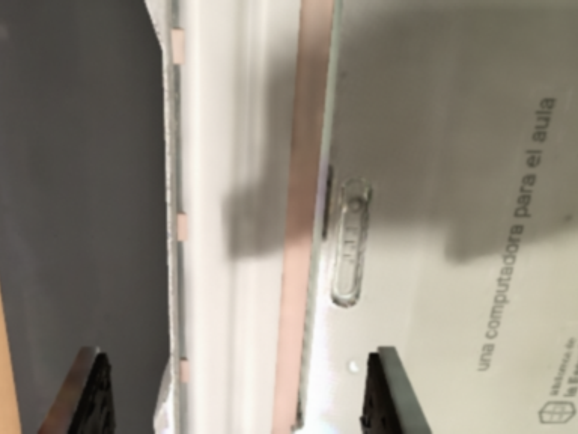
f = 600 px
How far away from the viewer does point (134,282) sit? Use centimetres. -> around 23.2 centimetres
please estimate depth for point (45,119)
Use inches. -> around 8.0 inches
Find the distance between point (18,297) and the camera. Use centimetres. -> around 23.2 centimetres
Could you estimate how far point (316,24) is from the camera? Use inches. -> around 6.6 inches
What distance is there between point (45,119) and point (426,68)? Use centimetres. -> around 12.7 centimetres
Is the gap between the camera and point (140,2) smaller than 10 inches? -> yes
